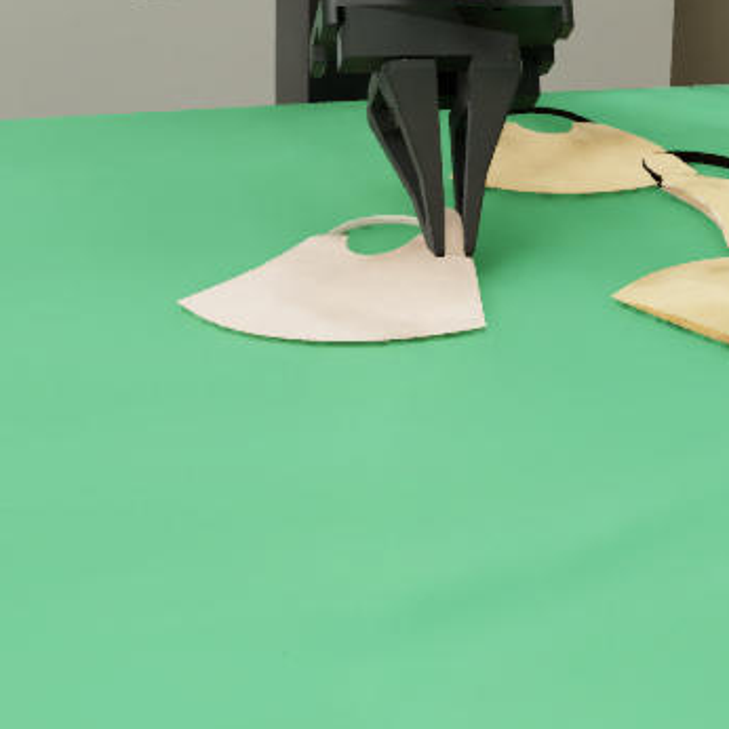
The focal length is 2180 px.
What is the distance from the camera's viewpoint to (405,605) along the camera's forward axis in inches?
24.10

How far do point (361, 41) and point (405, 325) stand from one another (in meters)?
0.119

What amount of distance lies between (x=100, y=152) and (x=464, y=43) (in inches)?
10.13

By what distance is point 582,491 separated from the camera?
0.684m

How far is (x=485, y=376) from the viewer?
0.778 metres

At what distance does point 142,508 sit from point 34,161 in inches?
15.79

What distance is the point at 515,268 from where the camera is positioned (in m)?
0.892

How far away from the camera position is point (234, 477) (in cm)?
69.4

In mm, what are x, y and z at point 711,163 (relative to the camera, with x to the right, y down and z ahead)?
(167, -97, 1042)

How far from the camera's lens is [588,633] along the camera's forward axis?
59.7cm

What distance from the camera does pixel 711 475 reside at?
696mm

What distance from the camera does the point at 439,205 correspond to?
2.825 feet

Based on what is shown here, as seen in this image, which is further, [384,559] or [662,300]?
[662,300]

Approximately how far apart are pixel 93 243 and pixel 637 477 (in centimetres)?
31.2

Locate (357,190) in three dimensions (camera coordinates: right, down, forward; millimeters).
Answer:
(-4, -79, 997)

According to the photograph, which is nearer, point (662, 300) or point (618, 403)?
point (618, 403)

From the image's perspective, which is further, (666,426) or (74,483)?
(666,426)
